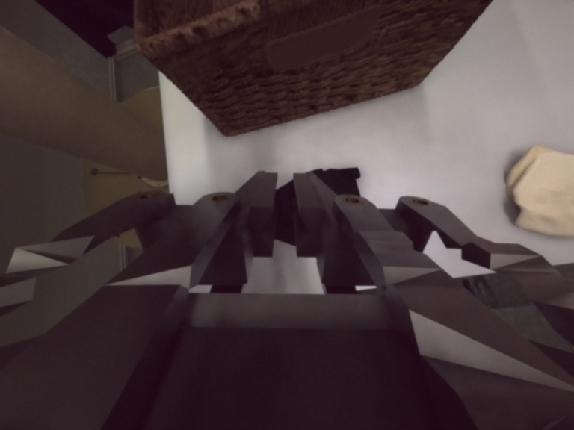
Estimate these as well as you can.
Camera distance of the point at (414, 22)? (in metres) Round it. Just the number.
0.14

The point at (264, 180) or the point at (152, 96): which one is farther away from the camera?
point at (152, 96)

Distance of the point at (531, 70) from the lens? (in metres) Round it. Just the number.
0.18

